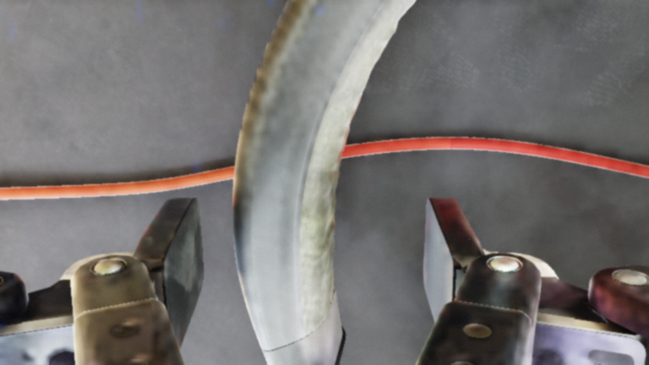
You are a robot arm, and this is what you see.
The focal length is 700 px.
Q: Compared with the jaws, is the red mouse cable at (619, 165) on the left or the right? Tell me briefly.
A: Right, judging by the image.
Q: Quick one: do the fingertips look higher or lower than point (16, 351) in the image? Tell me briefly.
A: The fingertips are higher in the image.
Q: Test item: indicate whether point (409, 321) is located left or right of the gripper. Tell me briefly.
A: Right, judging by the image.
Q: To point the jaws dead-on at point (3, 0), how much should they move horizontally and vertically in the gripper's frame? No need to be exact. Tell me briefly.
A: The offset is 0.08m to the left and 0.05m up.
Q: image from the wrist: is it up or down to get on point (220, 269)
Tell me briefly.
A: The answer is down.
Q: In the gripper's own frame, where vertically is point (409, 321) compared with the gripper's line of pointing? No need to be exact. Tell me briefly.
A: About 0.05m down.
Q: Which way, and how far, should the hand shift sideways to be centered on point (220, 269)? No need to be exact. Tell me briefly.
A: Something like 0.03m to the left.
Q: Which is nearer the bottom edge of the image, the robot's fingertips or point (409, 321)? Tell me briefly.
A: Point (409, 321) is closer to the bottom edge than the robot's fingertips.
